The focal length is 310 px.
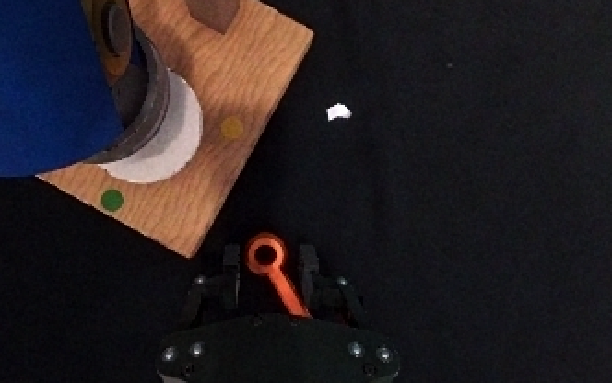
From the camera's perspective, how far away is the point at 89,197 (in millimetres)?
161

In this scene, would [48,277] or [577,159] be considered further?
[577,159]

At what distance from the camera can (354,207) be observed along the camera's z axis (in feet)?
0.68

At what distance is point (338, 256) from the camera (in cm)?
20.5

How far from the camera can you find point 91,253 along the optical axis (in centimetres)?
17.7

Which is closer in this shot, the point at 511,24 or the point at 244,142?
the point at 244,142

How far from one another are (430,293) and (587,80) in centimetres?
17.1

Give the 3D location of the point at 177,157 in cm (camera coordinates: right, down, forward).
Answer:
(-6.9, -1.8, 15.5)

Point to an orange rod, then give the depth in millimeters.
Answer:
(268, 238), 185 millimeters

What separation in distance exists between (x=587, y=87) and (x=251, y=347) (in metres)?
0.27

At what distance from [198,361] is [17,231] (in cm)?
16.2

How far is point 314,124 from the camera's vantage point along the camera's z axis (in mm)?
205

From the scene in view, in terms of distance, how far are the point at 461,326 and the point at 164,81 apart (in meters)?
0.23

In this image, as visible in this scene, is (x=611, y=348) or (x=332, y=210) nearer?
(x=332, y=210)

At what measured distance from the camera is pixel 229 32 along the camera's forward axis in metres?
0.18

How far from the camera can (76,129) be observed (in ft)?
0.21

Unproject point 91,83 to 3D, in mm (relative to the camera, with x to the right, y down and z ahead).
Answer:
(-46, -23, 61)

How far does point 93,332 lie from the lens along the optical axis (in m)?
0.17
